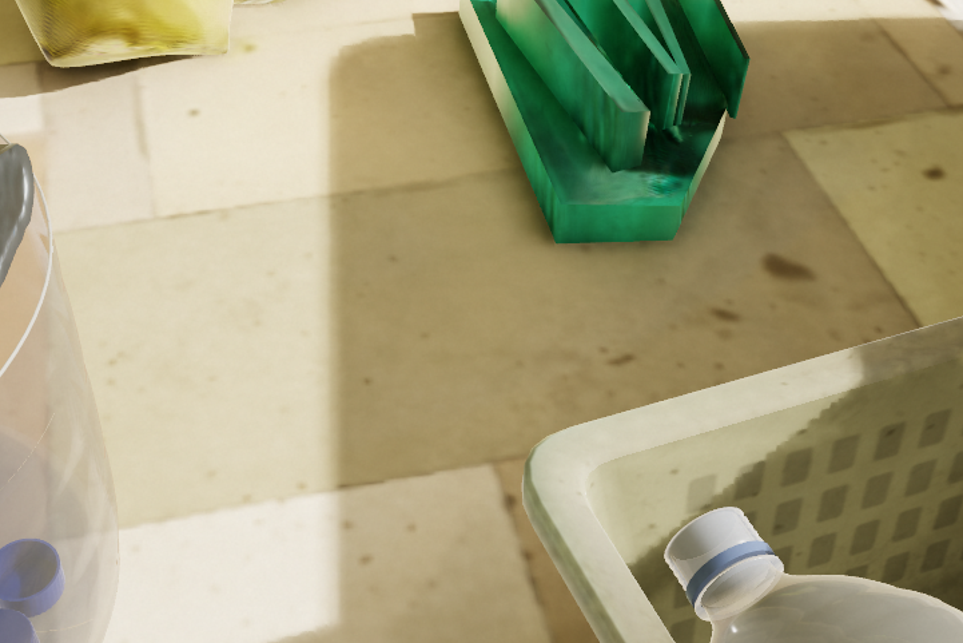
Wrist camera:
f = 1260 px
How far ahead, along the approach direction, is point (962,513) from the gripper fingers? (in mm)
272mm.
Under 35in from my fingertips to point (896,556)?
Yep.
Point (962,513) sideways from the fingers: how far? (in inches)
Right: 7.6in.
